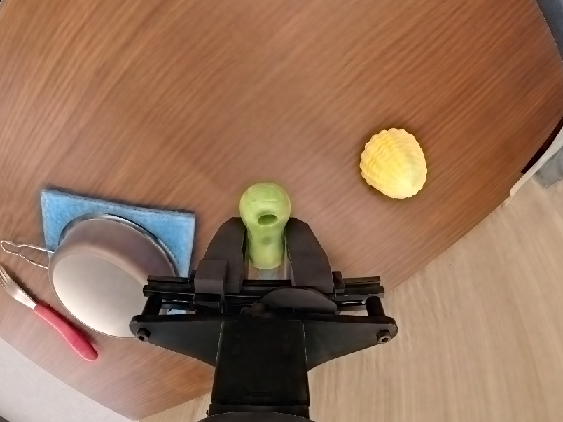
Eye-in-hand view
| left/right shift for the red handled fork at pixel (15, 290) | 231 millimeters to the left |
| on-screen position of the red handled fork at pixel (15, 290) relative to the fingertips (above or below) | below |
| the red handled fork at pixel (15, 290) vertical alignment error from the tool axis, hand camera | 91 millimeters down |
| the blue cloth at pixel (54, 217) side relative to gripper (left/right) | left |
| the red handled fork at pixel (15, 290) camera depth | 231 millimeters |
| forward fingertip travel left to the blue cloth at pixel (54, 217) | 26 millimeters |
